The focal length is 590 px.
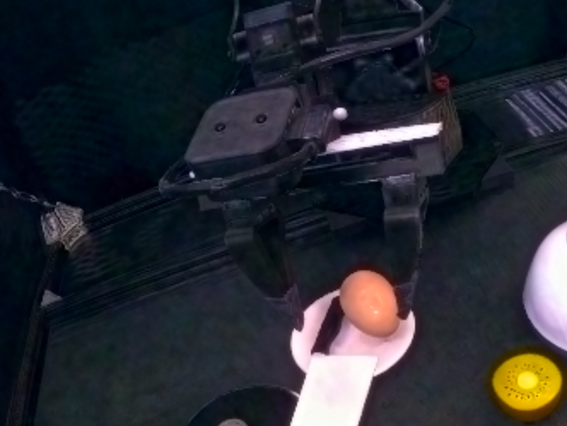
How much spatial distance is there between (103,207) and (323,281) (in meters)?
0.363

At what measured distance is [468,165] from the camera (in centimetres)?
55.7

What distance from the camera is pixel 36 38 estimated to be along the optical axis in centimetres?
63.3

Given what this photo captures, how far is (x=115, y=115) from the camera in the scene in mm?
710

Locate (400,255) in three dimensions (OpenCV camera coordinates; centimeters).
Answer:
(6.6, 2.4, 33.1)

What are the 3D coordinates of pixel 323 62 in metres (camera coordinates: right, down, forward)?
(0.019, -0.077, 0.296)

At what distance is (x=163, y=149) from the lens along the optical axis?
0.770 meters

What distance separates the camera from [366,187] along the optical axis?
0.577 meters

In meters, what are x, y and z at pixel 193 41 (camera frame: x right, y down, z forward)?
(-0.111, -0.201, 0.683)

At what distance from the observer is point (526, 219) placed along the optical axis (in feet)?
1.678

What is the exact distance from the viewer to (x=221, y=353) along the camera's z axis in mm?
504

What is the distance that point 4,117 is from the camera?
0.669 meters

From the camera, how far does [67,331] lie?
60.9cm
